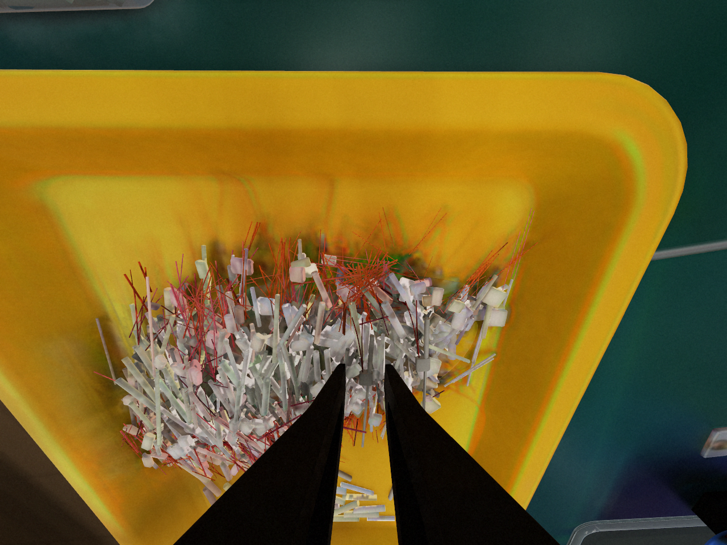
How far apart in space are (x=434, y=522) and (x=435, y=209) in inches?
3.79

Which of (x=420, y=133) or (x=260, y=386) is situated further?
(x=260, y=386)

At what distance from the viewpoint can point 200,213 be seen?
0.100 metres

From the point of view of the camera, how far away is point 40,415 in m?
0.103

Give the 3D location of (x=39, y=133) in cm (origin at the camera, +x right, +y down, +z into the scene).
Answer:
(-9.6, -4.1, 6.5)

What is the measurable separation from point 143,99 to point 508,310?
15.8 centimetres

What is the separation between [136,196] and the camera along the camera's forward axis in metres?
0.097

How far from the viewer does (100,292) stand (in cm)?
11.4

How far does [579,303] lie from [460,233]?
0.171 ft

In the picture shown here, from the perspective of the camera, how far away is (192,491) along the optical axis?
17.7 centimetres

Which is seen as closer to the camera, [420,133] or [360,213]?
[420,133]

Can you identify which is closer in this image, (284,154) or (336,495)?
(284,154)

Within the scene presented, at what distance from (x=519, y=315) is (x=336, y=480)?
0.346 ft

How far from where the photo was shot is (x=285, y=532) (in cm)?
3.4

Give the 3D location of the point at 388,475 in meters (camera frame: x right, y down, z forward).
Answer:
(0.019, 0.158, 0.170)

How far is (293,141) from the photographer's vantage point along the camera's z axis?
0.068 metres

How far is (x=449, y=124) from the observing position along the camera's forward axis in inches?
2.42
